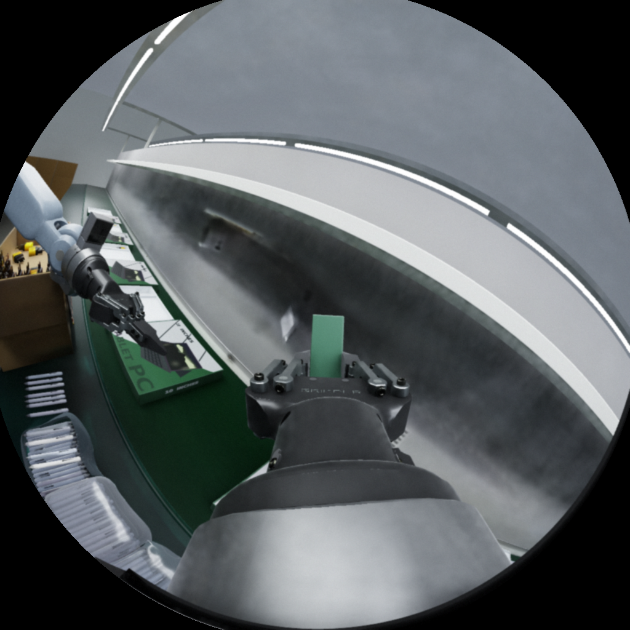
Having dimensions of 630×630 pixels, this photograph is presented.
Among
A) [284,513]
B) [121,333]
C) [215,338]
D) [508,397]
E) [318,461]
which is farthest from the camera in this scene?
[215,338]

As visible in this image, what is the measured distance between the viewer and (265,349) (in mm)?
651

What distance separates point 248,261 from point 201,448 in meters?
0.538

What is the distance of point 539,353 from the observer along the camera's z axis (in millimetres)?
198

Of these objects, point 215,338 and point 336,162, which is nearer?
point 336,162

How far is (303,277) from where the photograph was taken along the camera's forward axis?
58.7 cm

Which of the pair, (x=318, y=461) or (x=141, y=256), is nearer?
(x=318, y=461)

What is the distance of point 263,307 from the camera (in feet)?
2.128

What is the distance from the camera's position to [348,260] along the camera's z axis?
20.89 inches

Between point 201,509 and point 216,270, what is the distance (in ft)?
2.344

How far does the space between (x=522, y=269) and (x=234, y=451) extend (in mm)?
767

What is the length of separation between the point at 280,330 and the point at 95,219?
1.697ft

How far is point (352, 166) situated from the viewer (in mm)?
511

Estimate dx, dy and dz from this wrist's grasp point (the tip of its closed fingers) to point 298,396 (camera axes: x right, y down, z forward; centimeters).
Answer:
(-1.8, 0.2, -12.0)

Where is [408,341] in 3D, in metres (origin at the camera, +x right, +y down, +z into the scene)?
(0.208, 0.060, 0.474)

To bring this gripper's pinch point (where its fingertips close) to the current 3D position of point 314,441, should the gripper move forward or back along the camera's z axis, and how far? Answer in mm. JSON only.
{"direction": "back", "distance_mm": 171}

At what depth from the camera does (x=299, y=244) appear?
1.935 feet

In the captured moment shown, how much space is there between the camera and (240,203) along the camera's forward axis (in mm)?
691

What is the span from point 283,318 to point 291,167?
0.467m

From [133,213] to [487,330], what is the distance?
7.227 feet

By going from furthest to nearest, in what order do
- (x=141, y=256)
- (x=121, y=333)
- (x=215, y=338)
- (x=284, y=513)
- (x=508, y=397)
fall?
(x=141, y=256)
(x=215, y=338)
(x=121, y=333)
(x=508, y=397)
(x=284, y=513)

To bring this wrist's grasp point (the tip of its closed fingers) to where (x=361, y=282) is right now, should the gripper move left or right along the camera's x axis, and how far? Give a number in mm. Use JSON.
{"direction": "right", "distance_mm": 99}

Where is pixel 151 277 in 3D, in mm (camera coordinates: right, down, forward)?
(-746, -173, 836)

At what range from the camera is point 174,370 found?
0.499m

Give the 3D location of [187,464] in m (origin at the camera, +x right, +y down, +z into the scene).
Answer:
(-0.257, 0.300, 0.334)

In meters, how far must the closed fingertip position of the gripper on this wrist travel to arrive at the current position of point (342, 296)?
0.326
